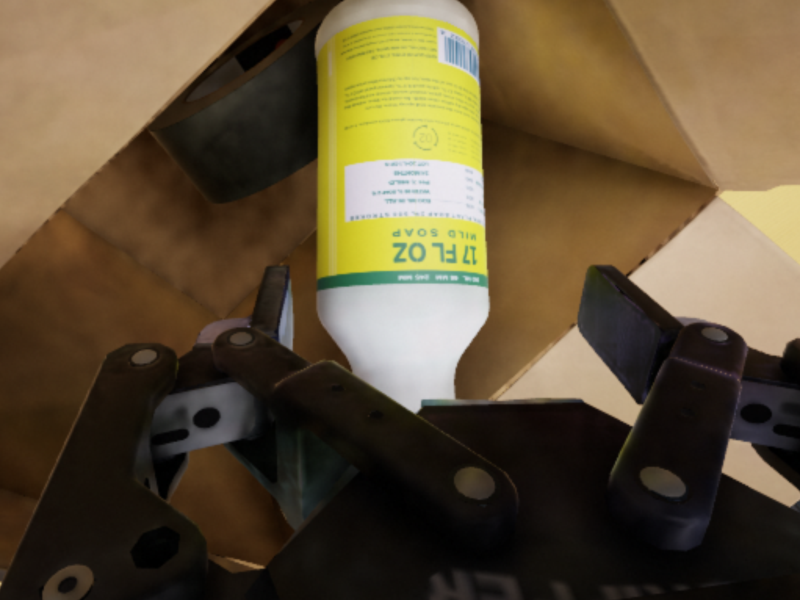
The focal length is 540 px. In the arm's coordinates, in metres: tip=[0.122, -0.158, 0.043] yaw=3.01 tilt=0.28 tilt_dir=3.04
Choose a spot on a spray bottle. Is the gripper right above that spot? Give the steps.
Spray bottle: pixel (418, 224)
Where the gripper would land: (408, 253)
Gap right in the picture ≈ 0.005 m
Gap up in the picture ≈ 0.008 m
Picture right, in the arm's axes = (cos(yaw), sin(yaw)) = (cos(3.01), sin(3.01)) = (-0.991, 0.131)
Picture up, in the arm's axes = (-sin(yaw), cos(yaw)) = (-0.131, -0.991)
Move = gap right × picture right + gap up × picture up = 0.005 × (-0.991, 0.131) + 0.008 × (-0.131, -0.991) = (-0.006, -0.007) m
New position = tip + move = (0.122, -0.158) + (-0.006, -0.007) = (0.116, -0.165) m
Length of the move = √((-0.006)² + (-0.007)²) = 0.009 m
Lined up (within 0.02 m)? 0.009 < 0.02, so yes
